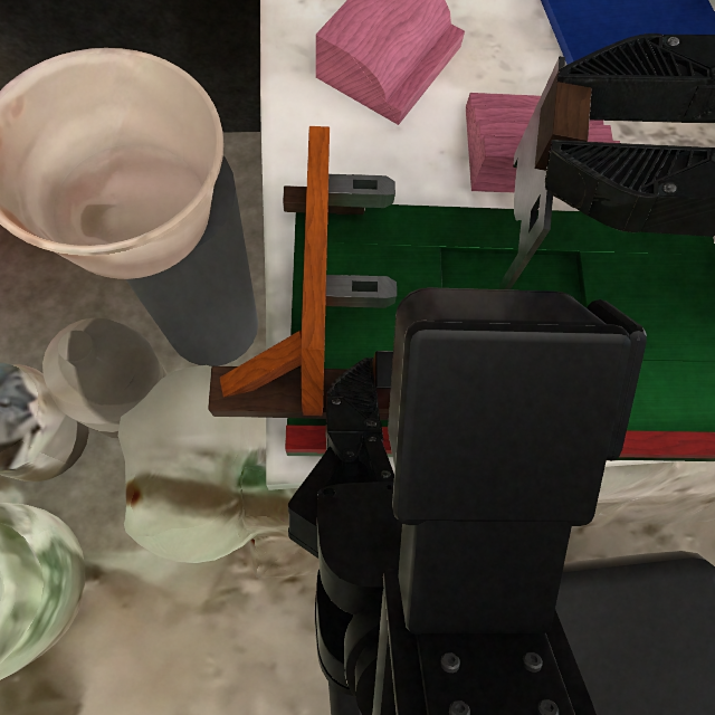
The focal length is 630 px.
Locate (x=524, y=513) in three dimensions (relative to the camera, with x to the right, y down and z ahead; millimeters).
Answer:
(35, 32, 130)

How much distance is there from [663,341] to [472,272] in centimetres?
12.7

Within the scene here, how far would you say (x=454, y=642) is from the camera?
5.51 inches

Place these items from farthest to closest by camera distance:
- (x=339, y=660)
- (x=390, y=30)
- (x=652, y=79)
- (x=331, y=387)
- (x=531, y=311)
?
(x=390, y=30)
(x=331, y=387)
(x=652, y=79)
(x=339, y=660)
(x=531, y=311)

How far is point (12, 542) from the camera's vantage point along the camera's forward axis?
0.839 meters

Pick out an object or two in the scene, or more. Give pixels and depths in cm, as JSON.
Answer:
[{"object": "pink basin", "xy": [118, 133], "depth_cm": 81.3}, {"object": "ovolo moulding length", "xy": [387, 59], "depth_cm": 42.6}, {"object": "cove knife", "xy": [569, 114], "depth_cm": 26.3}, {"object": "pale green container", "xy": [170, 467], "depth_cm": 88.8}]

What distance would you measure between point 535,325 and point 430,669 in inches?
3.02

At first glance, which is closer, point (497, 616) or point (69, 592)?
point (497, 616)

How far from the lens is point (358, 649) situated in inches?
7.27

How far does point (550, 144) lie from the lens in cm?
26.6

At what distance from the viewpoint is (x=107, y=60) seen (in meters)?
0.734

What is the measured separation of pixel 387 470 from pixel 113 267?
1.874ft

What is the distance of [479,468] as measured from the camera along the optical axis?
0.125 metres

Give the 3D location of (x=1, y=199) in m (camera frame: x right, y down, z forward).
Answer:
(-0.388, -0.172, 0.683)

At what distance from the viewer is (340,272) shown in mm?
395

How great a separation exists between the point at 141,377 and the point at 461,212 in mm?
749

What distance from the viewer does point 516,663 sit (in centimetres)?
13.6

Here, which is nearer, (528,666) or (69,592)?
(528,666)
